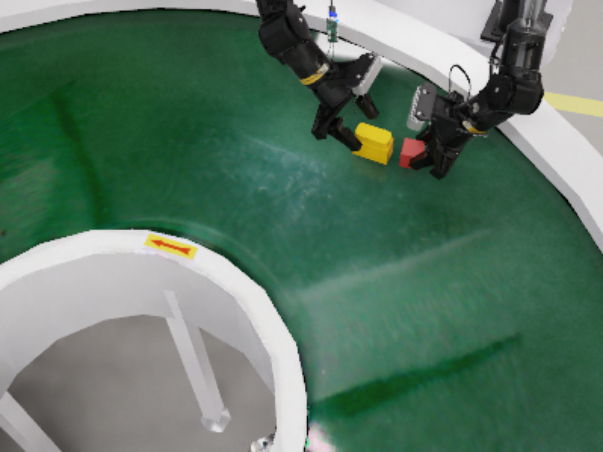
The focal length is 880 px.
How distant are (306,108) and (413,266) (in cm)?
36.2

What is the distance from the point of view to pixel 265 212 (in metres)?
1.445

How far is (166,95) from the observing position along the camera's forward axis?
157.8cm

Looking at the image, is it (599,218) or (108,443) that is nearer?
(599,218)

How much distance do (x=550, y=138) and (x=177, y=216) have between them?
2.066 feet

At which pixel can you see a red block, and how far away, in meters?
[410, 145], 1.459 meters

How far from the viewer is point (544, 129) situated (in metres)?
1.463

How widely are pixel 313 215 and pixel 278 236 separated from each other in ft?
0.226

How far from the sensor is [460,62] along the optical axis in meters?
1.543

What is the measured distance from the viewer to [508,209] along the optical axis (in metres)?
1.433

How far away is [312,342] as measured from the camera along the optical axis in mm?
1324

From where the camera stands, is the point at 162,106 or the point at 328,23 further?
the point at 162,106

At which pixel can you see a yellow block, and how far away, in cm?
(375, 136), 144.7 cm

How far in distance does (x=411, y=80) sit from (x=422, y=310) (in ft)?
1.489

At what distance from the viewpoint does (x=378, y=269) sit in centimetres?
138.4

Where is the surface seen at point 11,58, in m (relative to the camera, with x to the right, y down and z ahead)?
(-0.550, -0.318, 1.638)

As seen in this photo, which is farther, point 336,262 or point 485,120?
point 336,262

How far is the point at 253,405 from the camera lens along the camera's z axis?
83.50 inches

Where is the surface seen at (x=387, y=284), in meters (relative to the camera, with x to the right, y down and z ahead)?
(0.134, 0.092, 1.370)
